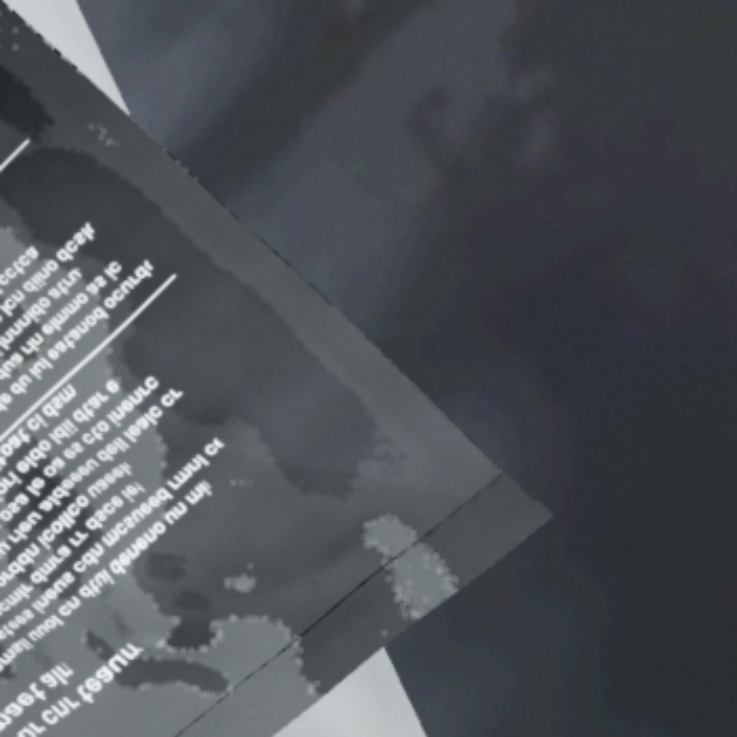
**Check whether the distance from the camera to the spot at column 118, row 432 exceeds 9 in. Answer yes or no.**
yes

**Estimate the distance from the camera to the spot at column 128, row 258. (in inches) A rough figure will do.**
12 in

**How far away from the viewer does the spot at column 61, row 30 sit? (in inches) A rough figure will do.**
27 in

**What is the Euclidean distance between the spot at column 97, row 166 and the spot at column 135, row 629? (in inches) A rough figure will do.**
3 in

**Depth of the spot at column 135, row 629 from the viewer? (in inches) A rough figure will do.**
13 in

**What's the depth of the spot at column 218, row 585 in this frame? (in inches) A rough figure will do.**
13 in

